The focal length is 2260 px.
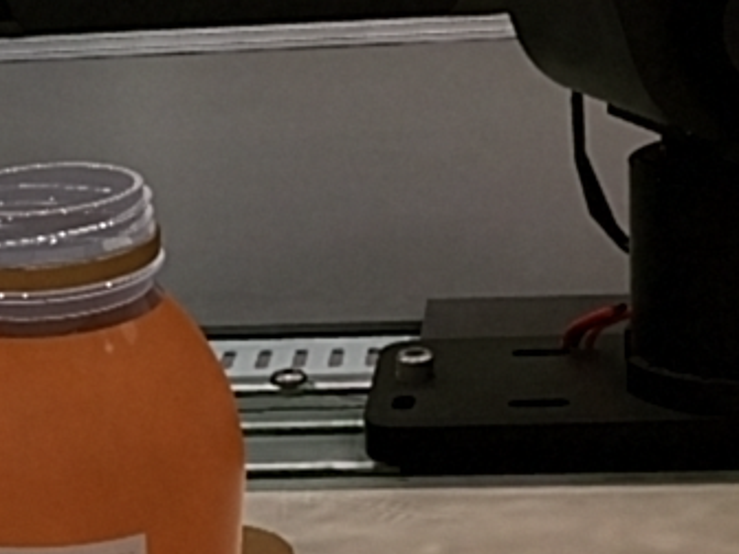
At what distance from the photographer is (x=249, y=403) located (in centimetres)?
63.4

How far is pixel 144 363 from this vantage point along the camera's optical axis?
0.37 m

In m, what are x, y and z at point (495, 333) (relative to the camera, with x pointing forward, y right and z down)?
(0.668, 0.037, 0.016)

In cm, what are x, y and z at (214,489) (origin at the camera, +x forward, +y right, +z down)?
(38.2, -2.6, 3.6)

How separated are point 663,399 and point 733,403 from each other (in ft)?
0.06

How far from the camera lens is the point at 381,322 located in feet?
2.28

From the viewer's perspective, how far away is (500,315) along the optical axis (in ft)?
2.24

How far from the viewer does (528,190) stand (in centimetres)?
83.5

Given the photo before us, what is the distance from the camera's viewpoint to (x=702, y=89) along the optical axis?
53.4 centimetres

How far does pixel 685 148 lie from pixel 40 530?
256 mm

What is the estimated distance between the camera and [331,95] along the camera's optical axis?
1015mm

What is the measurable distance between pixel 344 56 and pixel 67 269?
2.438ft

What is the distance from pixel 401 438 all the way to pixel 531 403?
0.122 ft

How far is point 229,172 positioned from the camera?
88.7 centimetres

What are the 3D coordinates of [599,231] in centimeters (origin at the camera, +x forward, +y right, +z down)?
(77.6, 7.8, -1.5)

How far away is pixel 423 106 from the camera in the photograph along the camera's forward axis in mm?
982
